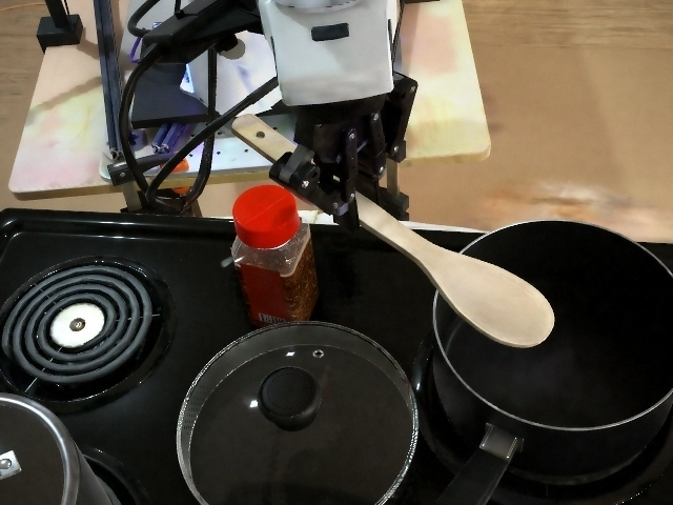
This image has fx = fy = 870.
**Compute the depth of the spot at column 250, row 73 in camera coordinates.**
1.189 meters

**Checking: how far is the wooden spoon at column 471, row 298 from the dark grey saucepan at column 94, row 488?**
0.314 meters

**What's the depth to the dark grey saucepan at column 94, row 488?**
0.652 meters

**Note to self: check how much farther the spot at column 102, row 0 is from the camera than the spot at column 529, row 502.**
0.748 meters

